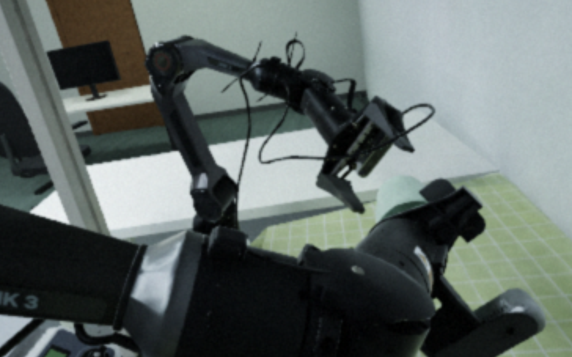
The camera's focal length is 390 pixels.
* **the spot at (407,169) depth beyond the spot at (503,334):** 83 cm.
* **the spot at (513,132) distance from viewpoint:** 91 cm.
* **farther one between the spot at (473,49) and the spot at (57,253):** The spot at (473,49).
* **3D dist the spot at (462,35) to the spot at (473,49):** 10 cm.
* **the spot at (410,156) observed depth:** 117 cm.
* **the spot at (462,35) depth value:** 114 cm.
